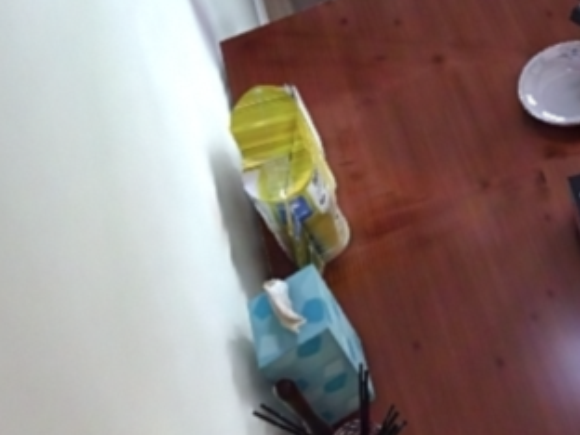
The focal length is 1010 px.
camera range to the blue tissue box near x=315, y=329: 1.4 meters.
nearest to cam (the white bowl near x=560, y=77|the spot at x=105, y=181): The spot at x=105, y=181.
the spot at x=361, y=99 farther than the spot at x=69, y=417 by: 1.1 meters.
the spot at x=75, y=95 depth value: 1.1 meters.
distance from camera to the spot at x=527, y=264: 1.6 meters.
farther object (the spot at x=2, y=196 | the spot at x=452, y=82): The spot at x=452, y=82.
